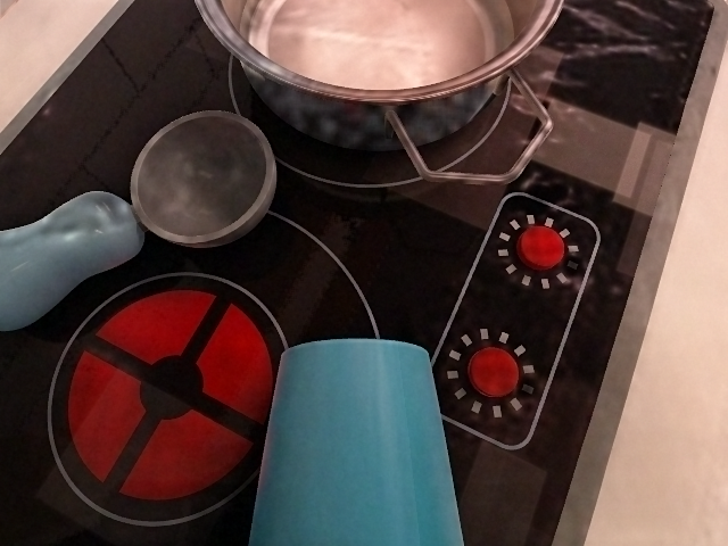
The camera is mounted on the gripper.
### Please report the distance between the lens and the point at <518, 477>. (in mm)
97 mm

### closer one? the point at <677, 31> / the point at <69, 302>
the point at <69, 302>

### What's the depth of the point at <418, 443> in this frame (mm)?
69 mm

### Tell me the distance from the viewpoint to the point at <217, 170>. (in mm)
118 mm

### Say the depth of the point at <256, 313>. (in mm)
109 mm

### Work out how far the point at <684, 259> is from the camera's viewpoint. (in mm)
117 mm

### Any idea how far the point at <518, 477> is from the point at <677, 31> (mm)?
151 mm

